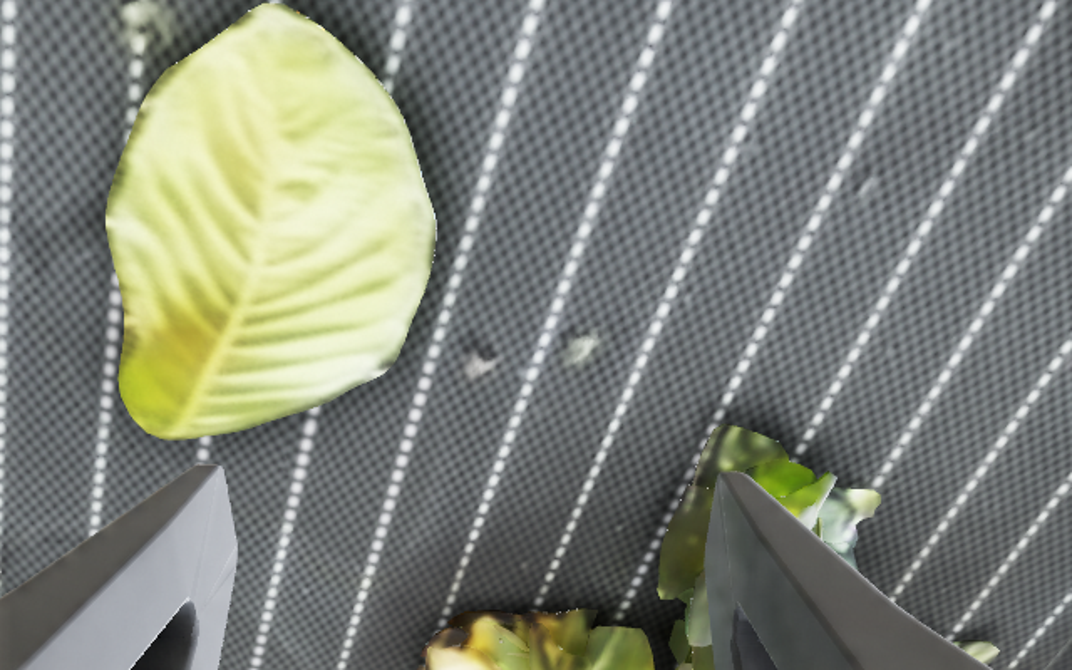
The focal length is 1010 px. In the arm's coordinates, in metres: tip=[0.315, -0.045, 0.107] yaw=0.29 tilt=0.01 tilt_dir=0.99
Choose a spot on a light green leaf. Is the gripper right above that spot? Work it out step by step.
Light green leaf: at (242, 277)
Spot straight below the gripper: (486, 205)
Offset right in the image ≈ -0.044 m
Offset up in the image ≈ -0.013 m
Image right, in the arm's axes = (cos(yaw), sin(yaw)) = (cos(0.29), sin(0.29)) = (0.958, 0.286)
Image up, in the arm's axes = (-sin(yaw), cos(yaw)) = (-0.286, 0.958)
Move = offset right × image right + offset up × image up = -0.044 × (0.958, 0.286) + (-0.013) × (-0.286, 0.958) = (-0.038, -0.025) m
Target = tip + move = (0.315, -0.045) + (-0.038, -0.025) = (0.277, -0.070) m
Length of the move = √((-0.038)² + (-0.025)²) = 0.045 m
Lined up (within 0.02 m)? 0.045 ≥ 0.02, so no
